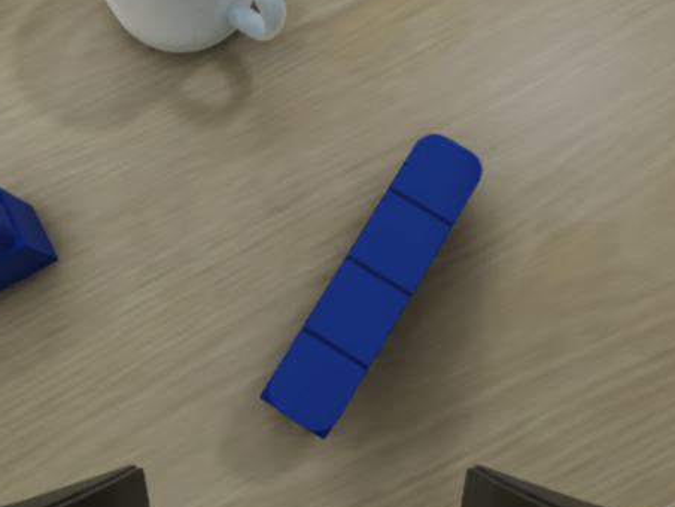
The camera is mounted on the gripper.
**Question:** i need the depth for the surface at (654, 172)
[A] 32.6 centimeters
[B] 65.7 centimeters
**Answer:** A

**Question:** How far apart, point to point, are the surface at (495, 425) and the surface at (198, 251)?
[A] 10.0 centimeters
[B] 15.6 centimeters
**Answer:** B

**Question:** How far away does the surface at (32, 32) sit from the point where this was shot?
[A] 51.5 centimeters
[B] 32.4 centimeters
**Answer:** B

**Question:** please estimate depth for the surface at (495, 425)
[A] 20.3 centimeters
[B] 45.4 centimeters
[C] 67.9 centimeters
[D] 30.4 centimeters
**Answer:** D

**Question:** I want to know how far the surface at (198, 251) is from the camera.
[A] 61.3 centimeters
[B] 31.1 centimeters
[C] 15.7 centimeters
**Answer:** B

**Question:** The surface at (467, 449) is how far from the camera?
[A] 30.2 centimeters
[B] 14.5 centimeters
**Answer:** A

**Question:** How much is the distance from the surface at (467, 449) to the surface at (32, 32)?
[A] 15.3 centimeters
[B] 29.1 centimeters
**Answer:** B

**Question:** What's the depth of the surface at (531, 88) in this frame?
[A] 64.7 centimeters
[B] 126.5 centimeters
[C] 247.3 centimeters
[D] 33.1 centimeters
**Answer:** D

